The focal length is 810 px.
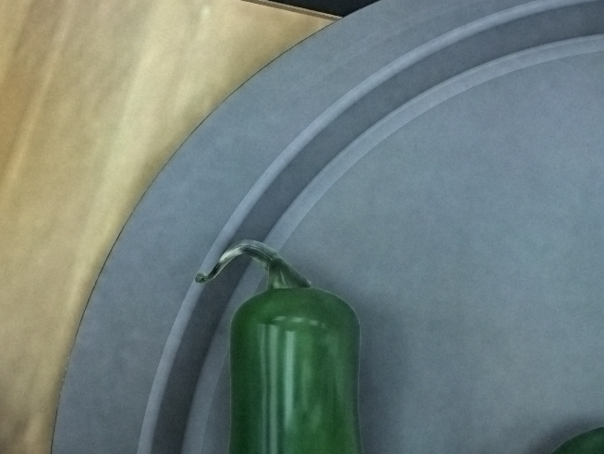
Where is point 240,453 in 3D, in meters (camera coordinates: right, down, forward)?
(-0.014, 0.053, 0.190)

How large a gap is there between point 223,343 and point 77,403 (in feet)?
0.139

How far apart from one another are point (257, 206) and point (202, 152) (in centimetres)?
2.2

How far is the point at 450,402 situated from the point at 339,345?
48 millimetres

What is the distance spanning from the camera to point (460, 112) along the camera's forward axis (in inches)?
9.71

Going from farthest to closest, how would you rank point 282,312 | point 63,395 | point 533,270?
1. point 533,270
2. point 63,395
3. point 282,312

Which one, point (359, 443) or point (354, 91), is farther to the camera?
point (354, 91)

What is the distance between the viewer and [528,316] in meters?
0.231

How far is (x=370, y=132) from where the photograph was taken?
0.802 ft

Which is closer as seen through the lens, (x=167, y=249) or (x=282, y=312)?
(x=282, y=312)

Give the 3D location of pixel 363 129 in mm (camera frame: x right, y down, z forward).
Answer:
(18, -29, 244)

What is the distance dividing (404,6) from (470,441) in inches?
5.00

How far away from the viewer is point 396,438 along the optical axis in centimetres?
22.2

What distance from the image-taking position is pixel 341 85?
239 millimetres

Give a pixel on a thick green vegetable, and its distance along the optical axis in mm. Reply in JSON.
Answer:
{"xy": [309, 431], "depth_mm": 187}

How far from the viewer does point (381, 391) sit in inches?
8.87

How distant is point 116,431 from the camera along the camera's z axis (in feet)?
0.699

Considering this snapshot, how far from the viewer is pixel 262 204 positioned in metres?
0.232
